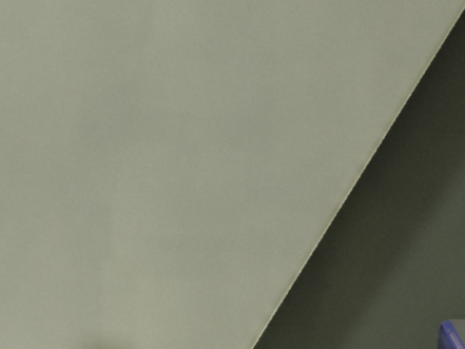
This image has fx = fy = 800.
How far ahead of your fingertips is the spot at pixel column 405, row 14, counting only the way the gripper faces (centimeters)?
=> 2.2
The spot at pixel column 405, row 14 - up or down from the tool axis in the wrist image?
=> up
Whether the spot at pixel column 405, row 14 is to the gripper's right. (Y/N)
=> Y
